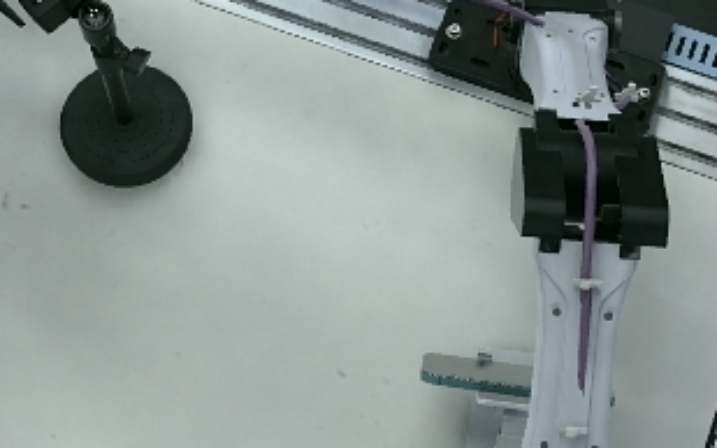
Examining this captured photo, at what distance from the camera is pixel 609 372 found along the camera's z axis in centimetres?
105.4

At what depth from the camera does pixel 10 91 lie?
1.461 meters

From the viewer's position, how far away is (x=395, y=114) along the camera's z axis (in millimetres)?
1457

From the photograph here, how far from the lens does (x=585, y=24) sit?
50.93 inches

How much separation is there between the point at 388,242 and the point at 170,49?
0.865 feet

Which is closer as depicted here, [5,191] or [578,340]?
[578,340]

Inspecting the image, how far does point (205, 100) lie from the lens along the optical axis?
1.460m

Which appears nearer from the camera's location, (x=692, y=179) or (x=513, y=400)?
(x=513, y=400)

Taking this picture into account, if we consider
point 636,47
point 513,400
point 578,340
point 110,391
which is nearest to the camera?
point 578,340

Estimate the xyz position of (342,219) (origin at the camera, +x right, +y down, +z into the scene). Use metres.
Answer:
(-0.014, -0.004, 1.422)

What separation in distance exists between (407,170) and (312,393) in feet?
0.701

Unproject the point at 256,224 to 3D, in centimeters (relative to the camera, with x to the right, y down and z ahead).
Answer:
(-8.7, 0.0, 142.0)

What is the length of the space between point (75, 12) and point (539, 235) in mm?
436

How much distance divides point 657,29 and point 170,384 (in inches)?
20.73

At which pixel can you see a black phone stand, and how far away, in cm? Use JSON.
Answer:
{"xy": [147, 126], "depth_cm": 142.8}

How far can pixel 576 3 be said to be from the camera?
1321 mm

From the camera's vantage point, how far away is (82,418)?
1.357m

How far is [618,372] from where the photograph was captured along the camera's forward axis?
4.516 ft
